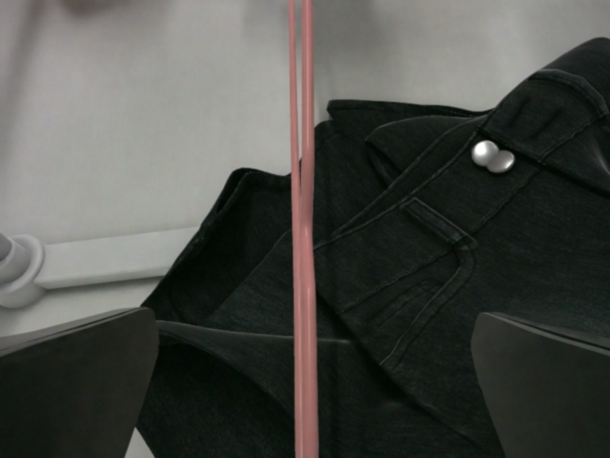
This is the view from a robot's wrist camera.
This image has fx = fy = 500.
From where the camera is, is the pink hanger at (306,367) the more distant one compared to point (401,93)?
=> no
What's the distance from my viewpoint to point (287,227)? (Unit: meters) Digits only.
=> 0.371
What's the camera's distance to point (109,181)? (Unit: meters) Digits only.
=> 0.429
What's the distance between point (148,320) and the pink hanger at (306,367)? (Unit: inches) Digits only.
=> 1.5
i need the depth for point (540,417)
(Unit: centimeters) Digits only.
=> 9.0
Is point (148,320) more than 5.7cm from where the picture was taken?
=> yes
